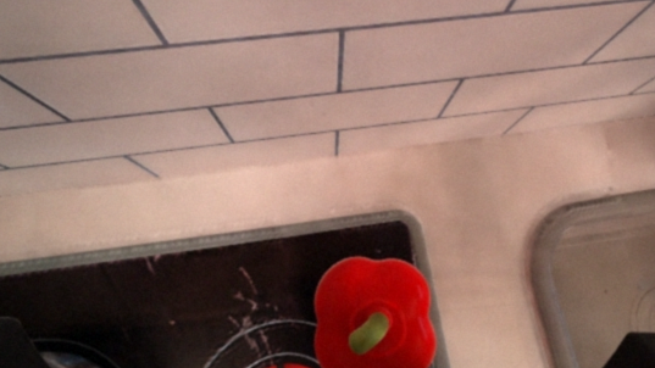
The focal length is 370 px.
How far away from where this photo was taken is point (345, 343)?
0.132 metres

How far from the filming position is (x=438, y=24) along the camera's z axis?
111mm

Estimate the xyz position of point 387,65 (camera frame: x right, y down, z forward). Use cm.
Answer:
(2.1, -4.2, 13.0)

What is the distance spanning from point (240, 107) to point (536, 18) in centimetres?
10.7

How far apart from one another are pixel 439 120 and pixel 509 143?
6.1 centimetres

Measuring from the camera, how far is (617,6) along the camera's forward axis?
11.2 centimetres

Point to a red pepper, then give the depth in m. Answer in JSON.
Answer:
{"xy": [372, 330], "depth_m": 0.118}

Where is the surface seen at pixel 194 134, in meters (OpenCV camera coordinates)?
(-0.057, -0.021, 0.165)

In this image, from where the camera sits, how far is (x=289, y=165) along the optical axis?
0.213 m

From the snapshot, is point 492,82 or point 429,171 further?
point 429,171

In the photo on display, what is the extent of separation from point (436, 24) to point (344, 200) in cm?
11.4

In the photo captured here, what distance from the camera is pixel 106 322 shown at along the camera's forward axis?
188mm

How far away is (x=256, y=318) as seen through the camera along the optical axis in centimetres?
18.8

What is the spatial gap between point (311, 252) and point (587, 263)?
205mm

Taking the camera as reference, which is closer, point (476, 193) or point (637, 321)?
point (476, 193)

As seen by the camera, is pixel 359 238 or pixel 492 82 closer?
pixel 492 82

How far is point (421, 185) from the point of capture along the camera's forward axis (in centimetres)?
20.9

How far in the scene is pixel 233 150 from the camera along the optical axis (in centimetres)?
18.8
